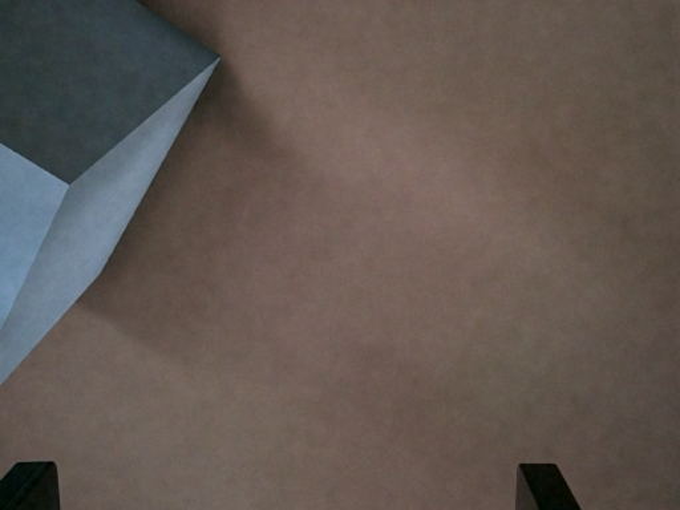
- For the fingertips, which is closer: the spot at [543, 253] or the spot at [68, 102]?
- the spot at [68, 102]
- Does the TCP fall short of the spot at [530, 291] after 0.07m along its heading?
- yes
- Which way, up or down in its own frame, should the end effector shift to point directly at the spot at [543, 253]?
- up
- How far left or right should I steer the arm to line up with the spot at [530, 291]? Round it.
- 0.07m to the right
